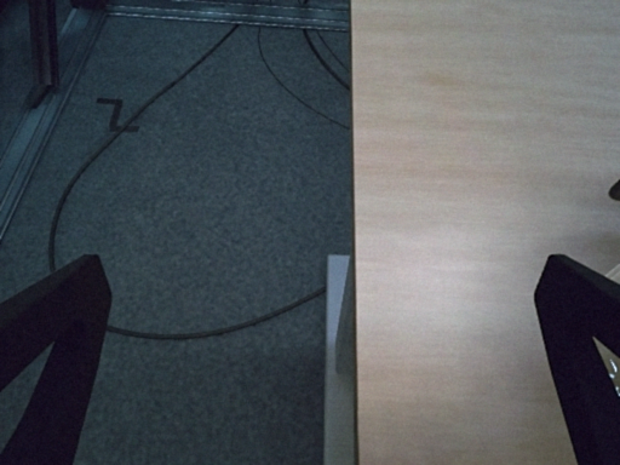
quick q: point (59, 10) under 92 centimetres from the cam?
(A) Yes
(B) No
(B) No
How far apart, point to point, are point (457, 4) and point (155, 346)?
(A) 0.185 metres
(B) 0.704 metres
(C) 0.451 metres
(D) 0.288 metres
(B) 0.704 metres
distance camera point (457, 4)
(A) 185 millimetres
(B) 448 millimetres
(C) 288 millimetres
(C) 288 millimetres
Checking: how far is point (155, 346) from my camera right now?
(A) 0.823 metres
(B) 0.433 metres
(A) 0.823 metres
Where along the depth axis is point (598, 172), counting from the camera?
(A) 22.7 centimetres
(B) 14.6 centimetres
(A) 22.7 centimetres
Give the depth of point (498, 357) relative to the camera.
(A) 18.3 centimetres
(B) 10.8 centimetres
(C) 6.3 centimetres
(A) 18.3 centimetres
